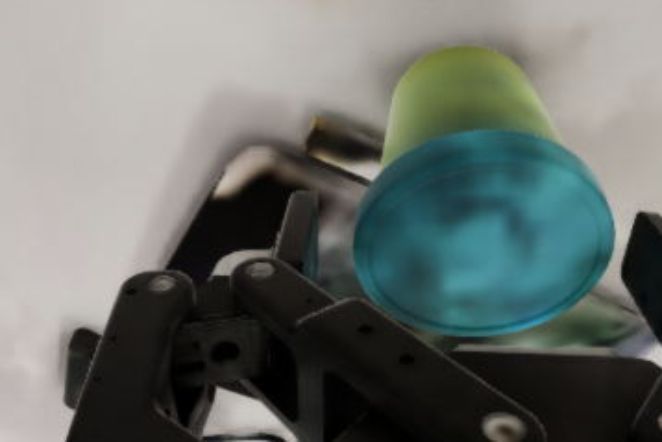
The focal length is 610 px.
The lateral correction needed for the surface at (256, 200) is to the left.
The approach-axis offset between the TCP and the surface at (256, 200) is 6.4 centimetres.
